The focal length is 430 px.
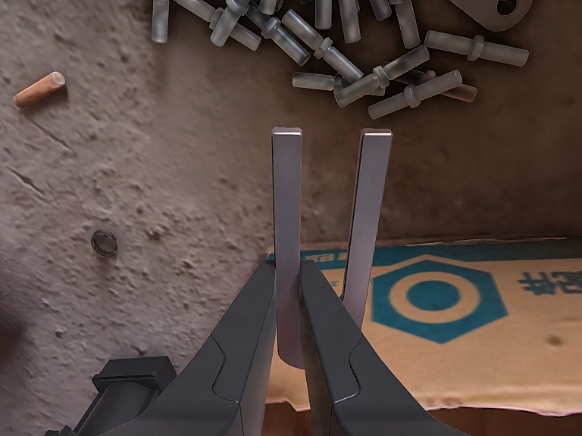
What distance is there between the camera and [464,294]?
8.57 inches

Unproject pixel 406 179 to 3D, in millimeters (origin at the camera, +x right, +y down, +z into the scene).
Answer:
(71, -24, 265)

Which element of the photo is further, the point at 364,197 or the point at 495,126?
the point at 495,126

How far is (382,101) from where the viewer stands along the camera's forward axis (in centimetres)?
23.7

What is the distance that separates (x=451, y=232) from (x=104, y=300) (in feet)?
0.917

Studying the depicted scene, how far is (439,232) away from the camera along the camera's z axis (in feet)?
0.912

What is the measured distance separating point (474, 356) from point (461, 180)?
116 mm

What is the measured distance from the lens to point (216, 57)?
249mm

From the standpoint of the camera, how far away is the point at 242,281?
32.5 cm

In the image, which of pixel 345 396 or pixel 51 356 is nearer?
pixel 345 396

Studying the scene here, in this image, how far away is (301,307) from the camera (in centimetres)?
10.8

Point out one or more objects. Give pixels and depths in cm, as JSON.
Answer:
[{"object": "small dark metal ring", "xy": [100, 252], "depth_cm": 33.0}, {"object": "stud", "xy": [402, 9], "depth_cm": 21.2}]

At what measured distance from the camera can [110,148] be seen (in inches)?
11.41

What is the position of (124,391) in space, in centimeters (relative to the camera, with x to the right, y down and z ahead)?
(-13.7, 14.4, 35.5)

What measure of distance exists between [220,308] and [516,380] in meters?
0.227

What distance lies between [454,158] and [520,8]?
0.082 meters

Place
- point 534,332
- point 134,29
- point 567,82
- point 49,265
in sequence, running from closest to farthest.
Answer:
point 534,332 → point 567,82 → point 134,29 → point 49,265

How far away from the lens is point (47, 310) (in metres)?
0.379
